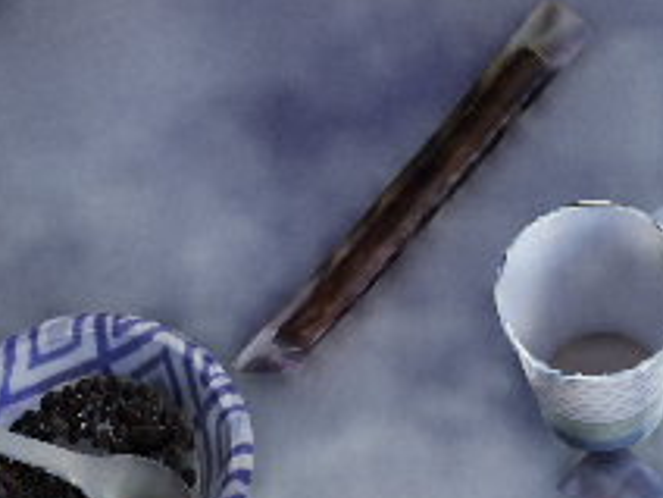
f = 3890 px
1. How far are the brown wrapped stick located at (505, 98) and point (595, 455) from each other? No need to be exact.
roughly 0.2 m
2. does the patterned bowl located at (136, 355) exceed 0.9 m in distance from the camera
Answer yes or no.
yes
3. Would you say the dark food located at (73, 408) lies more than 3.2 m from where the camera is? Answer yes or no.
no
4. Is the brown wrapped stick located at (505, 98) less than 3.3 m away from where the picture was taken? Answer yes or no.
yes
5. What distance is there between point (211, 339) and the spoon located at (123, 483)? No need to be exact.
roughly 0.1 m
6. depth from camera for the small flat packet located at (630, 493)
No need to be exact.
roughly 1.8 m
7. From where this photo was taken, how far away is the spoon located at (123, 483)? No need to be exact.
roughly 1.8 m
